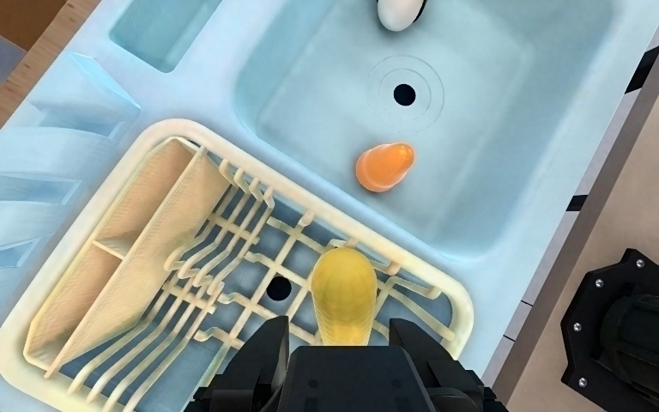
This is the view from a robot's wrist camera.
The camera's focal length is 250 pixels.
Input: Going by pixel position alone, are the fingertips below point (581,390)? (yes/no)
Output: No.
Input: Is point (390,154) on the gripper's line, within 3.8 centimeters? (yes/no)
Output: no
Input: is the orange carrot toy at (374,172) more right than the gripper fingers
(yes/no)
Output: yes
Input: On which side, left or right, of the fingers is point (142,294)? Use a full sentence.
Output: For alignment with point (142,294), the direction of travel is left.
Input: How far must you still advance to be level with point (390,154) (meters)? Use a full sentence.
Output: Ignoring sideways offset, point (390,154) is ahead of the fingertips along the gripper's axis by 0.023 meters.
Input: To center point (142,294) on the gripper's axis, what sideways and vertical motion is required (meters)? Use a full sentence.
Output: The alignment correction needed for point (142,294) in the end effector's frame is 0.104 meters left and 0.016 meters up.
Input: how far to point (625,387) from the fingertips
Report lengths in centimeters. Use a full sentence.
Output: Point (625,387) is located 34.3 centimeters from the end effector's fingertips.
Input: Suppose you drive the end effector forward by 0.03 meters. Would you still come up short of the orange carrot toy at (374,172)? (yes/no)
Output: yes
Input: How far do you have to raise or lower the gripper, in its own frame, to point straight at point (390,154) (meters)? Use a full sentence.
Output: The up/down offset of point (390,154) from the tool axis, in gripper coordinates, is 0.091 meters up.
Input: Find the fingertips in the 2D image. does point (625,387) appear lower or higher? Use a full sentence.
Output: In the 2D image, point (625,387) appears lower than the fingertips.
